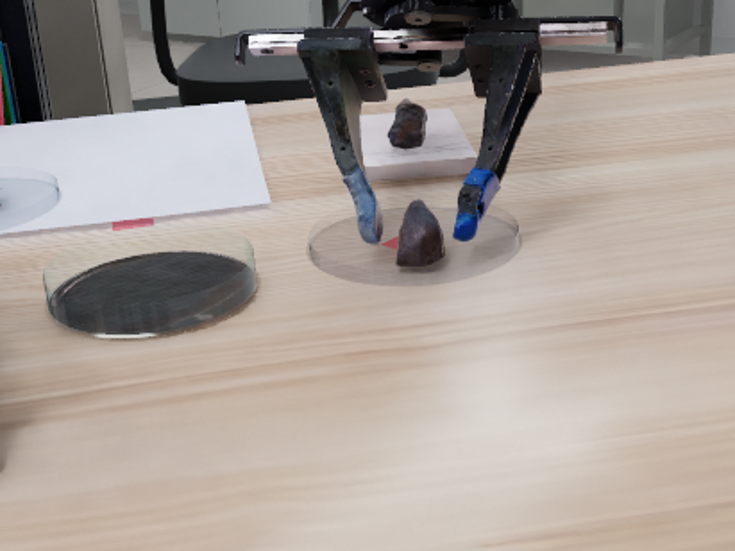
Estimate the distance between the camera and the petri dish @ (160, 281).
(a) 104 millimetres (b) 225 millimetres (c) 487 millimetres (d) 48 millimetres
c
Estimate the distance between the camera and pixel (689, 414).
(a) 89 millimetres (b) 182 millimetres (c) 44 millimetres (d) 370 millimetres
d
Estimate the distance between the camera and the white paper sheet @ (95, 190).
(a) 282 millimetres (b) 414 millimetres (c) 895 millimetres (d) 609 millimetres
d
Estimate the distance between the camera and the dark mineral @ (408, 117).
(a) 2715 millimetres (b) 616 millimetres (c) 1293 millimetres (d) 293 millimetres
b
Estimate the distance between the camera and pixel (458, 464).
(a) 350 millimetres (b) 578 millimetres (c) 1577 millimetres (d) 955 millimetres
a
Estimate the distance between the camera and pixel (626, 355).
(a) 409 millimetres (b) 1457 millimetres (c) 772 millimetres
a
